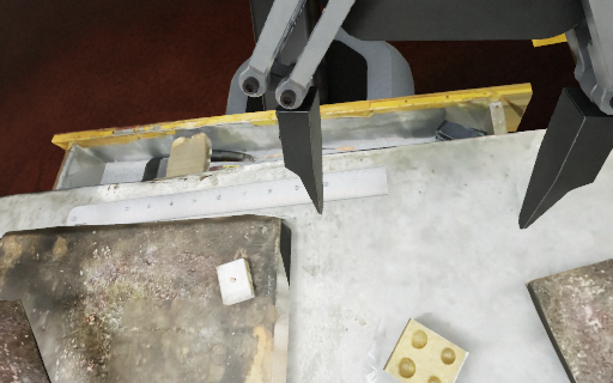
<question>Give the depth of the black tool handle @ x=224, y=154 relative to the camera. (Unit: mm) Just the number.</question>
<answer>617</answer>
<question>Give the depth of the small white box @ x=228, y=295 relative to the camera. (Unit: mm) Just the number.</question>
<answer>269</answer>
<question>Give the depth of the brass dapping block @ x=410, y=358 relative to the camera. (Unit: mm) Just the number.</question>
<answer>223</answer>
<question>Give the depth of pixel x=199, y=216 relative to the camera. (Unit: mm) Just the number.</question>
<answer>342</answer>
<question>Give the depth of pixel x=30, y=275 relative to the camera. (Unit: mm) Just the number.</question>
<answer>337</answer>
